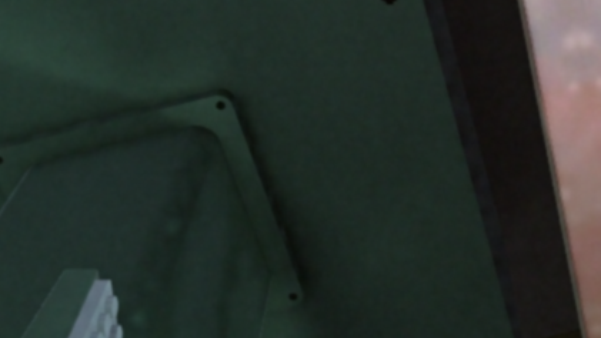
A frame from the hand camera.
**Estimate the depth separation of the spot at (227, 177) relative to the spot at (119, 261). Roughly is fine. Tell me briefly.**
Around 0.14 m, I think.

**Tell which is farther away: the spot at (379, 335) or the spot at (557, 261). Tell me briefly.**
The spot at (557, 261), by depth.

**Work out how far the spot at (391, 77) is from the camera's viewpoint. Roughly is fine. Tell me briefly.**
Depth: 0.69 m.

